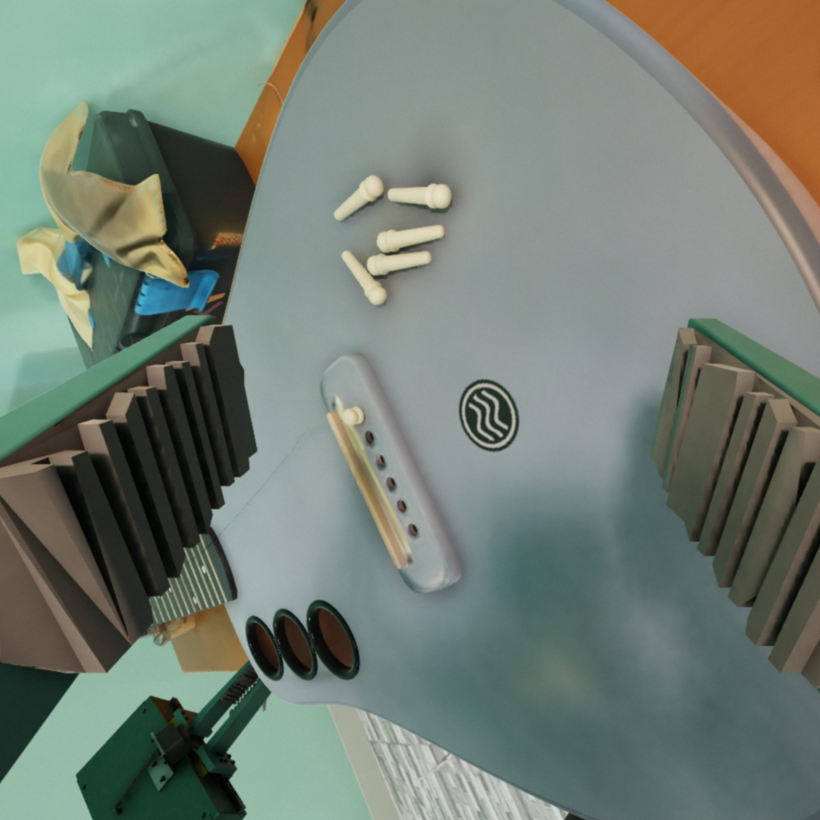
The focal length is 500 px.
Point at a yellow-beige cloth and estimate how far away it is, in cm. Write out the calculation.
Location: (115, 223)
Opposite edges: (47, 141), (188, 285)
Size in the image = sqrt((188 - 47)^2 + (285 - 141)^2) = 202 px
Physical size: about 13.4 cm
Depth = focal length * physical size / size in the image = 500 * 13.4 / 202 = 33.2 cm
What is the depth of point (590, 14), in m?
0.128
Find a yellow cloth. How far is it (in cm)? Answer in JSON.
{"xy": [35, 259], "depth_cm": 41.9}
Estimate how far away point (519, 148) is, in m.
0.148
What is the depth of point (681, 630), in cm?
14.8
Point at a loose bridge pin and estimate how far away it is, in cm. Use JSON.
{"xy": [399, 240], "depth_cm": 17.9}
